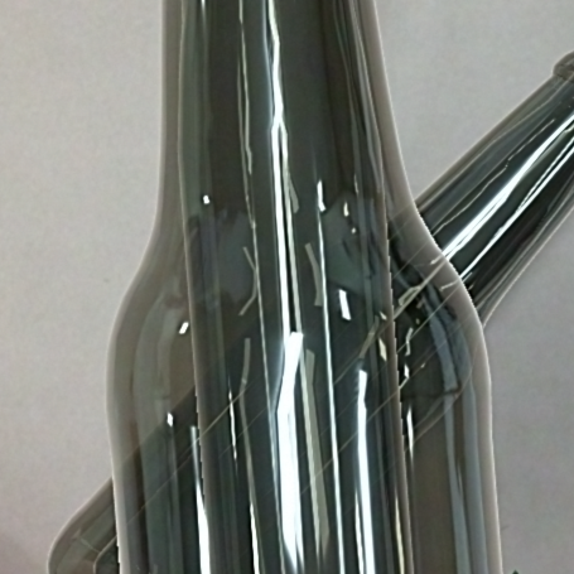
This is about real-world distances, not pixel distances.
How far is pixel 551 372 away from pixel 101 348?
0.428ft

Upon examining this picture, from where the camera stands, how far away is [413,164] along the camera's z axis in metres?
0.280

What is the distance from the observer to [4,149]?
0.303 meters

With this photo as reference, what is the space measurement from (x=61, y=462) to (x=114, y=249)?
0.066 meters

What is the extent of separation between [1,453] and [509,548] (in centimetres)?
15.3

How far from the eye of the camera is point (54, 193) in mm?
300

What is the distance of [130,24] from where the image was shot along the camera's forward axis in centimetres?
29.6

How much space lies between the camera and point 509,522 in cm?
27.3

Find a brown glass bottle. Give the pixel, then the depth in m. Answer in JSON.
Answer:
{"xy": [256, 274], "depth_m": 0.116}

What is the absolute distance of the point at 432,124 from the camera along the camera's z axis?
279mm

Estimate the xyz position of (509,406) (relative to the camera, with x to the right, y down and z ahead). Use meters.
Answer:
(0.061, 0.033, 0.273)

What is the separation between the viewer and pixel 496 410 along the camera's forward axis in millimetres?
274

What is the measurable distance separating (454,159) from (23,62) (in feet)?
0.434

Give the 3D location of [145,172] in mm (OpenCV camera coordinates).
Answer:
(-42, -34, 295)

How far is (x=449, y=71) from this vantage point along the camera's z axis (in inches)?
10.96
